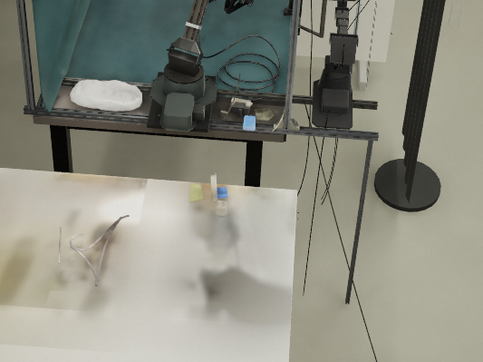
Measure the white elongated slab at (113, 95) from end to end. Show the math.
Real size ≈ 22.0 cm
Endpoints: (70, 95), (142, 95)
Size in the image = 142 − 70 = 72 px
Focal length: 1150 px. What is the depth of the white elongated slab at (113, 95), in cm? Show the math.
Depth = focal length × real size / size in the image = 1150 × 22.0 / 72 = 351.4 cm
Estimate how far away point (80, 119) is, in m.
3.485
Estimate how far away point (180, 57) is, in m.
3.481
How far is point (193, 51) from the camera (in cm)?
347.3
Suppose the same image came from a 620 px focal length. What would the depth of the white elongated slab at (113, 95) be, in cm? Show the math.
Depth = focal length × real size / size in the image = 620 × 22.0 / 72 = 189.4 cm
